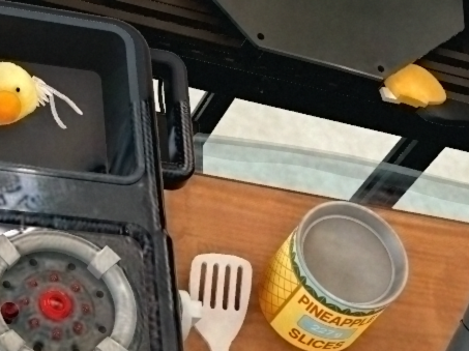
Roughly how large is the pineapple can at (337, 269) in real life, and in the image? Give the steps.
Actual span ≈ 8.5 cm
Opposite edges: (274, 332), (386, 221)
Apparent span = √((386 - 274)² + (332 - 221)²) = 158 px
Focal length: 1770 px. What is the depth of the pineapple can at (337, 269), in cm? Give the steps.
Depth = focal length · actual span / apparent span = 1770 · 8.5 / 158 = 95.2 cm
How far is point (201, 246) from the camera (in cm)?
96.9
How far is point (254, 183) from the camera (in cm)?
100.6
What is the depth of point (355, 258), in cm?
94.5
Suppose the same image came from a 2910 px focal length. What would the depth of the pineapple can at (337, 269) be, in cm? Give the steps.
Depth = focal length · actual span / apparent span = 2910 · 8.5 / 158 = 156.6 cm
